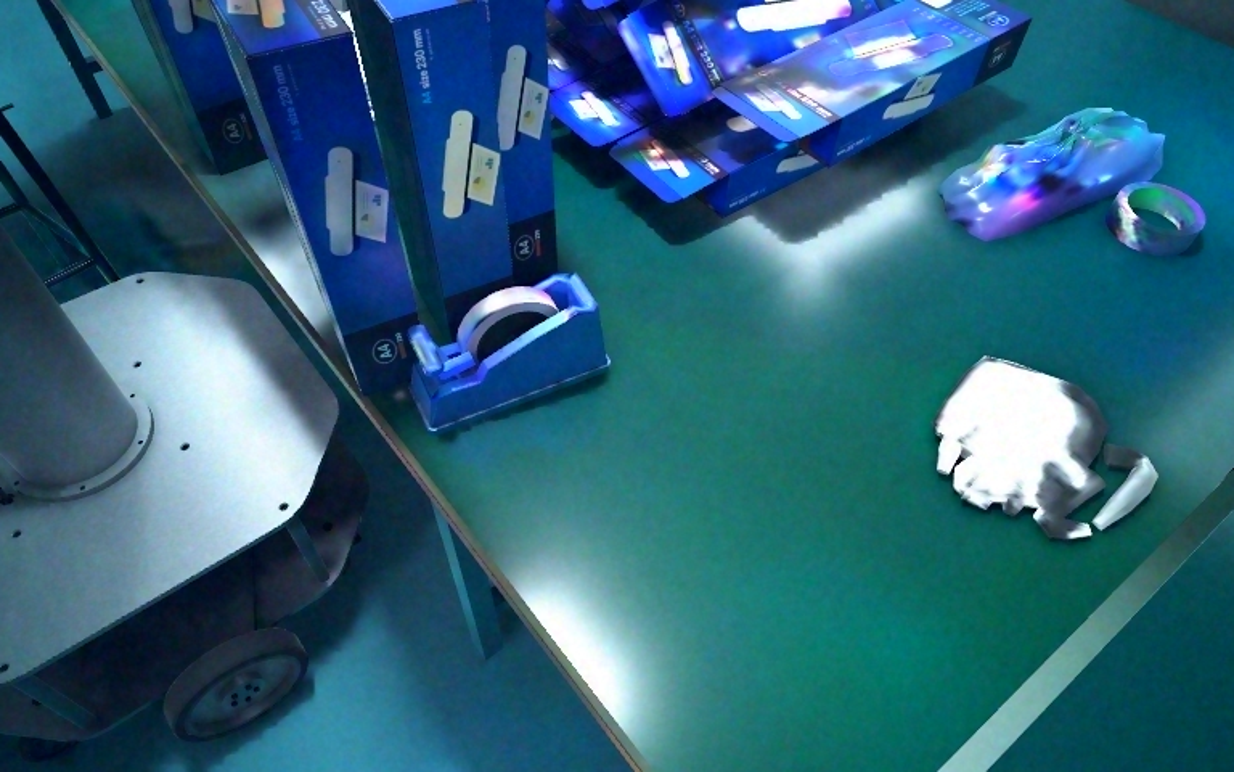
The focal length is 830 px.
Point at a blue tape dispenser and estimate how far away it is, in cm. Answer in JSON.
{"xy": [556, 351], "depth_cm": 79.7}
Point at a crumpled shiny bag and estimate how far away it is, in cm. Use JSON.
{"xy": [997, 206], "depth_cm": 98.4}
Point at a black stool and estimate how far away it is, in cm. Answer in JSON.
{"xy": [49, 190], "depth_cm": 152.0}
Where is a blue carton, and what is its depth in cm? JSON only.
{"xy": [314, 95], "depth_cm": 58.6}
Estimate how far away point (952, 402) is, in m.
0.818
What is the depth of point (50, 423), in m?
1.014
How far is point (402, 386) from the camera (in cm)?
83.5
